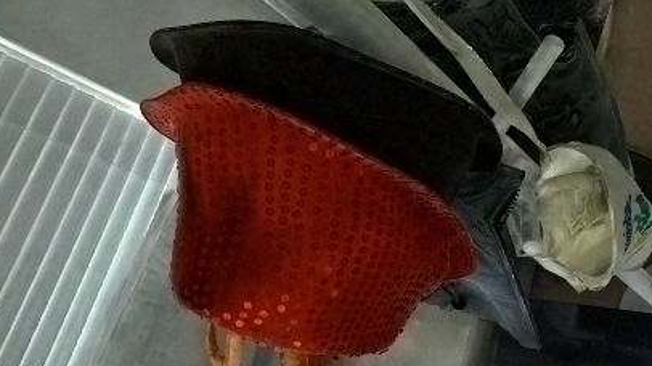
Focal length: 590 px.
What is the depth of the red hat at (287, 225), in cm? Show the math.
Physical size ≈ 12.6 cm
Edges: (229, 335), (335, 136)
Size in pixels = sqrt((335 - 229)^2 + (335 - 136)^2) = 225 px
Distance from the camera = focal length * physical size / size in pixels = 590 * 12.6 / 225 = 33.0 cm
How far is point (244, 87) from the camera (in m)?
0.31
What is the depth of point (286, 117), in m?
0.30
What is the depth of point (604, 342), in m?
1.18
